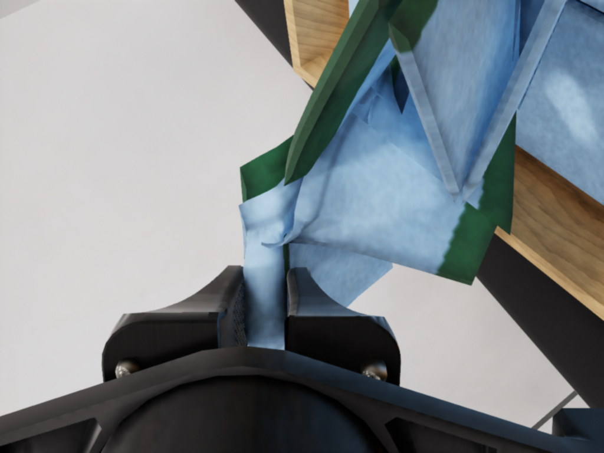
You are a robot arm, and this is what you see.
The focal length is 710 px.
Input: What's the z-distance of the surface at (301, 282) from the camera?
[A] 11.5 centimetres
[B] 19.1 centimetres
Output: B
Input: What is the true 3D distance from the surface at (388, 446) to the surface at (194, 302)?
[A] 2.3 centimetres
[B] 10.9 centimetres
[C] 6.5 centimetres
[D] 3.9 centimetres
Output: C
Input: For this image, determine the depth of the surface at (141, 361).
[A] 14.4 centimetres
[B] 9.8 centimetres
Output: A
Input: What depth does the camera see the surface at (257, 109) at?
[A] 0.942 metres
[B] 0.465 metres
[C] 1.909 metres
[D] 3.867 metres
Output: B
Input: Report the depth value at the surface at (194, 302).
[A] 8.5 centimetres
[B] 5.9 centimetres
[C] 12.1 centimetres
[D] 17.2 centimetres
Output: D
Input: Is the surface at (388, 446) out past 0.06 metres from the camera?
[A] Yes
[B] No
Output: A
